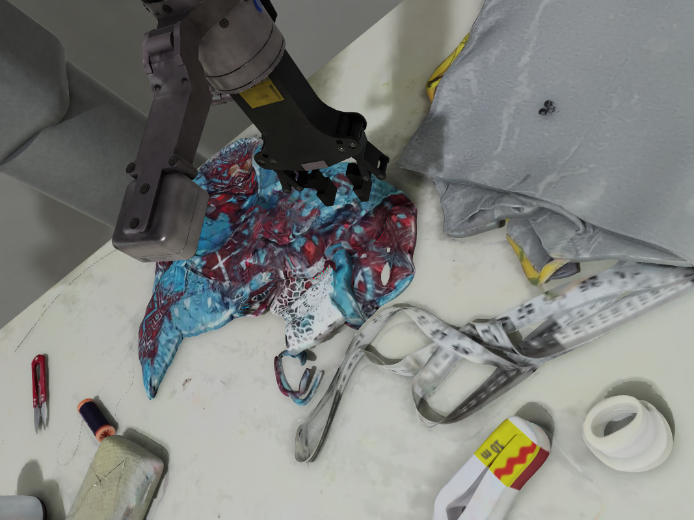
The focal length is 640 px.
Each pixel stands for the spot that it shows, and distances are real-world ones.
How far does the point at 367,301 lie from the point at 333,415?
107 mm

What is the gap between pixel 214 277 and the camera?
681mm

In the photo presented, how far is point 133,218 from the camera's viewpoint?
1.087 feet

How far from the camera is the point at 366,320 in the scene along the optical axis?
1.924 feet

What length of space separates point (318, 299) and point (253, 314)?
90 millimetres

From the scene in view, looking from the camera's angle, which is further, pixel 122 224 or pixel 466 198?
pixel 466 198

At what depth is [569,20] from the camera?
0.576 metres

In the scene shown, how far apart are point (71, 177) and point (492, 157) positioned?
54.5cm

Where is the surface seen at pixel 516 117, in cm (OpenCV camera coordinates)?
(15.0, -12.7, 56.7)

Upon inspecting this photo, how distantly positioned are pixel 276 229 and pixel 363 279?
0.390 feet

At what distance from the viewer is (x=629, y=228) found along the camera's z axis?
1.540 ft

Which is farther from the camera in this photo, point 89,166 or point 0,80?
point 89,166

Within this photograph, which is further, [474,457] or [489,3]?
[489,3]

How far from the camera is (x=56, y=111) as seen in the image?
29.48 inches

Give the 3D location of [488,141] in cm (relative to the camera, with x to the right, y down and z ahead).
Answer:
(12.6, -10.6, 57.1)

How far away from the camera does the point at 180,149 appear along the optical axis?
341 mm

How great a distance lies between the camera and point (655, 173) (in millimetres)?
482
